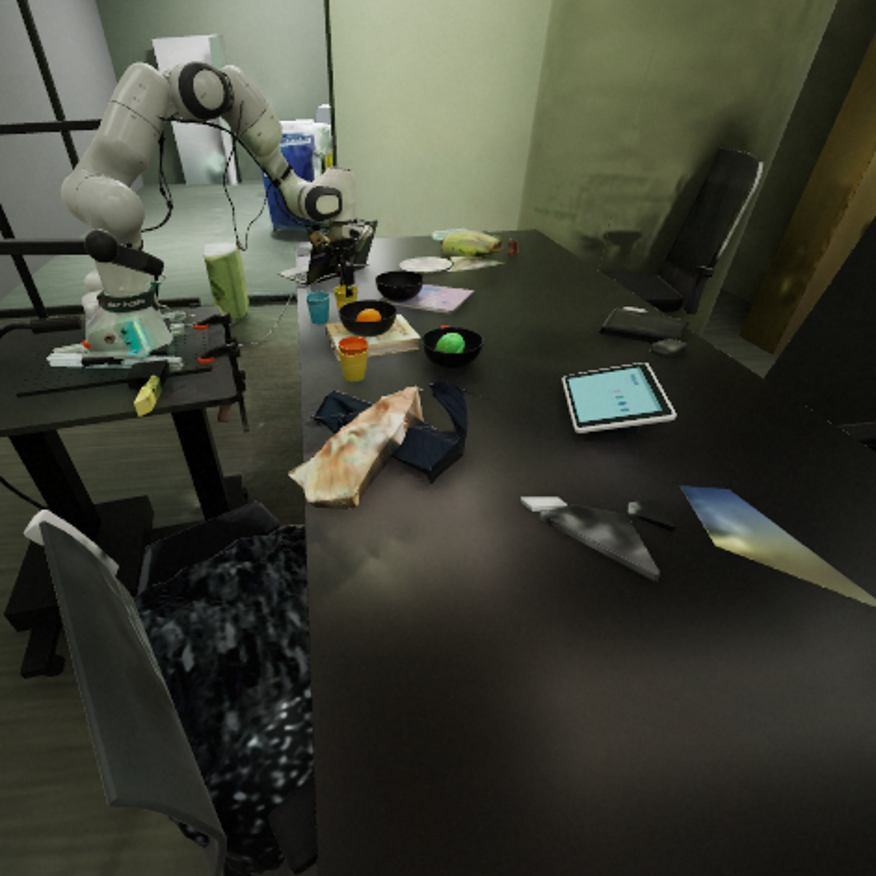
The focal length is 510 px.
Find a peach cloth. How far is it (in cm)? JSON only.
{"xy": [348, 480], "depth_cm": 98.2}
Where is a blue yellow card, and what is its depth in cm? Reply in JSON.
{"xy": [724, 523], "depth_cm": 92.0}
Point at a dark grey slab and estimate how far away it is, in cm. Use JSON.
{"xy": [622, 318], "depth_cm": 158.8}
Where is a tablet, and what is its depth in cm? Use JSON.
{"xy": [616, 410], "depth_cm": 112.3}
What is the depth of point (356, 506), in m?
0.979
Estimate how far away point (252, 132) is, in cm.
124.5
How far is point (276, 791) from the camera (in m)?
0.627
